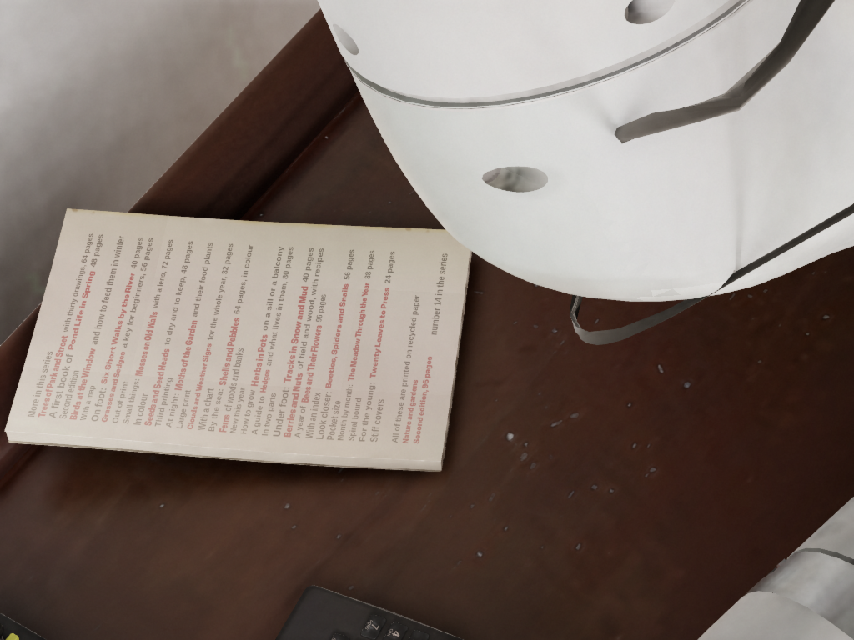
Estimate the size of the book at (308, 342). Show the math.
True size ~ 18.7 cm
Opposite edges: (35, 326), (458, 352)
Apparent size = sqrt((458 - 35)**2 + (352 - 326)**2) = 424 px
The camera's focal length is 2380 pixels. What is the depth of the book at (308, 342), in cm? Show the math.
Depth = focal length * true size / apparent size = 2380 * 18.7 / 424 = 105.0 cm
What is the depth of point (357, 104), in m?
1.153
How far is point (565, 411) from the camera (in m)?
1.007
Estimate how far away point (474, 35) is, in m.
0.473
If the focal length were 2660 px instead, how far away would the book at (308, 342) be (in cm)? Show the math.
Depth = focal length * true size / apparent size = 2660 * 18.7 / 424 = 117.3 cm
